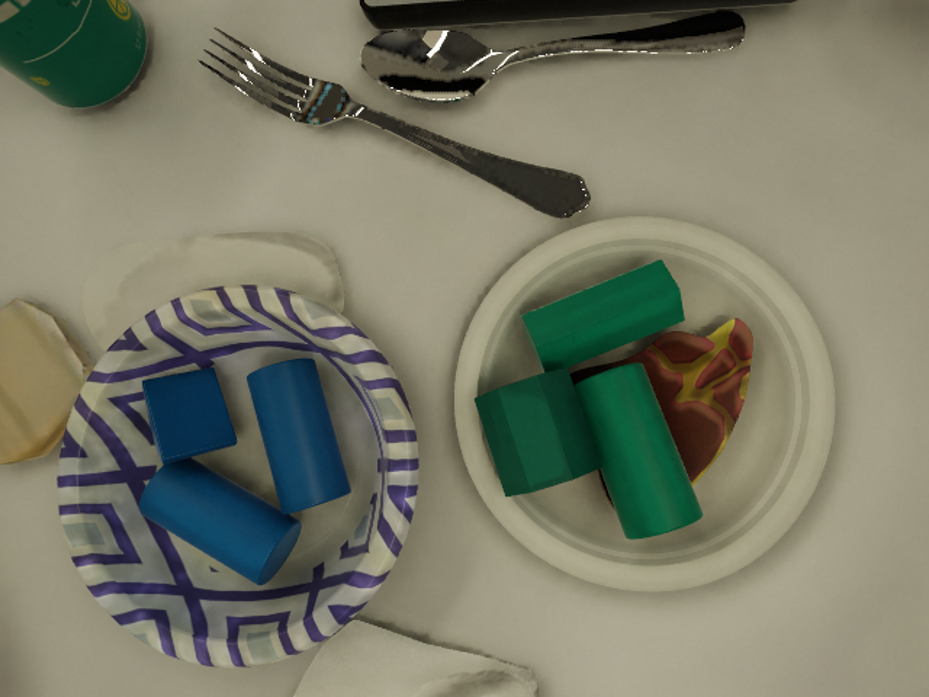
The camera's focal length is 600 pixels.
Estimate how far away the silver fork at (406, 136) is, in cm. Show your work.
Physical size ≈ 19.1 cm
Opposite edges: (210, 56), (584, 208)
Size in the image = √((584 − 210)² + (208 − 56)²) = 404 px
Depth = focal length × physical size / size in the image = 600 × 19.1 / 404 = 28.4 cm
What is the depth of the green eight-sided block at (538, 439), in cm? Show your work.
Physical size ≈ 4.0 cm
Opposite edges: (519, 380), (554, 484)
Size in the image = √((554 − 519)² + (484 − 380)²) = 110 px
Depth = focal length × physical size / size in the image = 600 × 4.0 / 110 = 21.8 cm
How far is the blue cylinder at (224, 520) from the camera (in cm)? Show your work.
Physical size ≈ 6.4 cm
Opposite edges: (151, 478), (287, 557)
Size in the image = √((287 − 151)² + (557 − 478)²) = 157 px
Depth = focal length × physical size / size in the image = 600 × 6.4 / 157 = 24.5 cm
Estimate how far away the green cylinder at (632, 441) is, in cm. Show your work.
Physical size ≈ 6.0 cm
Opposite edges: (606, 370), (666, 532)
Size in the image = √((666 − 606)² + (532 − 370)²) = 173 px
Depth = focal length × physical size / size in the image = 600 × 6.0 / 173 = 20.8 cm
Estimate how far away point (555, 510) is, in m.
0.250
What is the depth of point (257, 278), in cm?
28.4
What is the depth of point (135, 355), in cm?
24.8
